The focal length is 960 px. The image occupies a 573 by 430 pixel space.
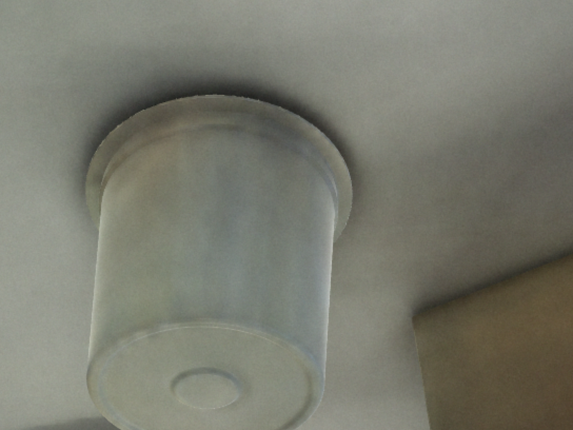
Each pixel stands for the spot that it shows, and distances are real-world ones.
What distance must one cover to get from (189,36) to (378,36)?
31 mm

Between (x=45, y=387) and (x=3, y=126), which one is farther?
(x=45, y=387)

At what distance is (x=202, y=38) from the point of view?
0.158 m

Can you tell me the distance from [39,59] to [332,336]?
0.094m

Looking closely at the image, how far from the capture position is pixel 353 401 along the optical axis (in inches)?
9.31

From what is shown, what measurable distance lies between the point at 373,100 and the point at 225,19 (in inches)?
1.20

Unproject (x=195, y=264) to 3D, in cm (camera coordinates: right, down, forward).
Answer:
(-1.3, 0.7, 14.2)

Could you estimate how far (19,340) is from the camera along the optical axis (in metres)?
0.215

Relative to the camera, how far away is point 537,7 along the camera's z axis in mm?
155

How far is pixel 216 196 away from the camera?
0.497 ft

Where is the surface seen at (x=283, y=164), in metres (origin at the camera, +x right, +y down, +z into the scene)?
(0.000, -0.008, 0.162)

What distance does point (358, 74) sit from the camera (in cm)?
16.4

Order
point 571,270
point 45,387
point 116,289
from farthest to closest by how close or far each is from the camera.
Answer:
point 45,387 → point 571,270 → point 116,289

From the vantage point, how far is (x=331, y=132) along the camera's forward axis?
17.3 centimetres

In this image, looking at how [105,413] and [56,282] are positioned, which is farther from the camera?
[56,282]

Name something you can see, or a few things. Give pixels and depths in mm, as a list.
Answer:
- coffee pod (244, 200): 152 mm

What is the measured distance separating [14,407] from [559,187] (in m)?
0.139

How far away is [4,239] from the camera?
19.1 centimetres
